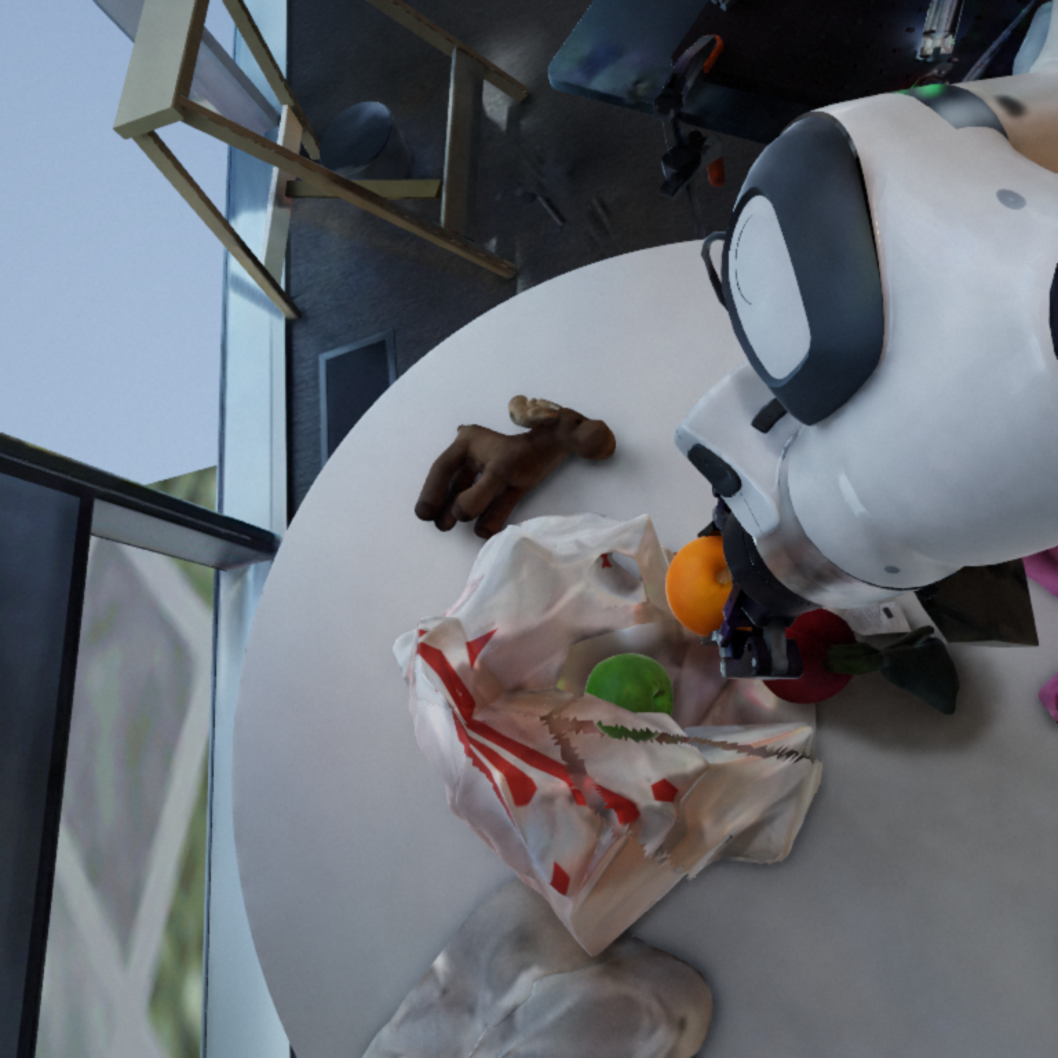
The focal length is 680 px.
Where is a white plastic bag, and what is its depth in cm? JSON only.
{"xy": [554, 783], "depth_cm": 48.7}
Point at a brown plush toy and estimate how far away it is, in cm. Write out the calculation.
Pixel: (491, 506)
Edge pixels: (420, 519), (578, 411)
Apparent size = √((578 - 420)² + (519 - 411)²) = 191 px
True size ≈ 19.9 cm
Depth = focal length · true size / apparent size = 680 · 19.9 / 191 = 70.8 cm
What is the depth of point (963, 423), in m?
0.194
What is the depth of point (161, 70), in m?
1.338
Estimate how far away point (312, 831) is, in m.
0.725
